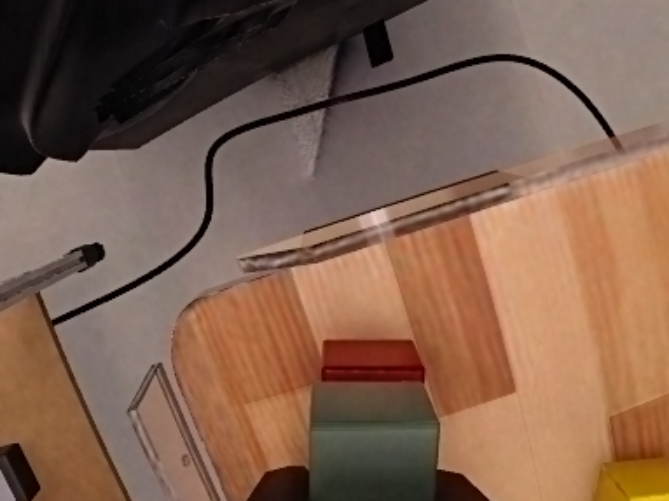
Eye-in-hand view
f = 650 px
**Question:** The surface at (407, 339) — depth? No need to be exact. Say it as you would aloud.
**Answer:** Eight inches

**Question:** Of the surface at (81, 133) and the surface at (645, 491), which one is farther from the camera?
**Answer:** The surface at (81, 133)

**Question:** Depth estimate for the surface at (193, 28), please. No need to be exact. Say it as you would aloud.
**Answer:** Eleven inches

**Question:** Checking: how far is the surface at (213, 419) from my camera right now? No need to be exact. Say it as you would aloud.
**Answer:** Eight inches

